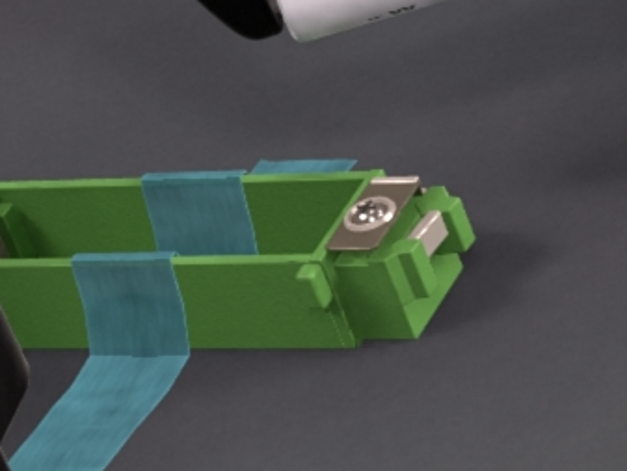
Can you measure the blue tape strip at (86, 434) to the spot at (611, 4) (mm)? 102 mm
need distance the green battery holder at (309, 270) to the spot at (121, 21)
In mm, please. 115 mm
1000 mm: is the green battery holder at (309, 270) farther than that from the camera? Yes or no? no
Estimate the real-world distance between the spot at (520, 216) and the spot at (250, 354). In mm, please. 39 mm
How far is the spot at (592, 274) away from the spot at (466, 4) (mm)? 80 mm
